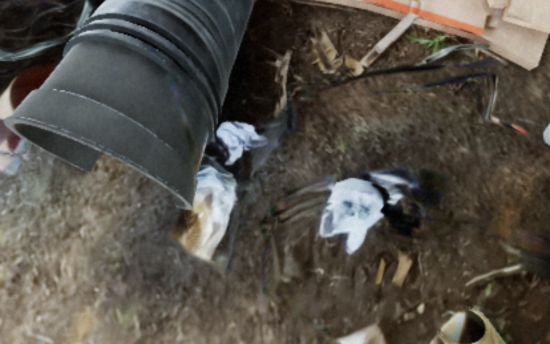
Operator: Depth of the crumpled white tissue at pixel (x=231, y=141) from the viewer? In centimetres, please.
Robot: approximately 30.6 cm
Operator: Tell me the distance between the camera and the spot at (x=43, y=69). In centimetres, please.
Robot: approximately 24.4 cm
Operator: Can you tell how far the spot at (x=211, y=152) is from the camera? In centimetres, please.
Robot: approximately 30.9 cm
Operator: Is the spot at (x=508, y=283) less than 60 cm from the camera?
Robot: yep
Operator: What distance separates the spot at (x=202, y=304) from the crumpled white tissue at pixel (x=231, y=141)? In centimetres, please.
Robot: approximately 17.3 cm
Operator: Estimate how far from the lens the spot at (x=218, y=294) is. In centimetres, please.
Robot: approximately 28.4 cm
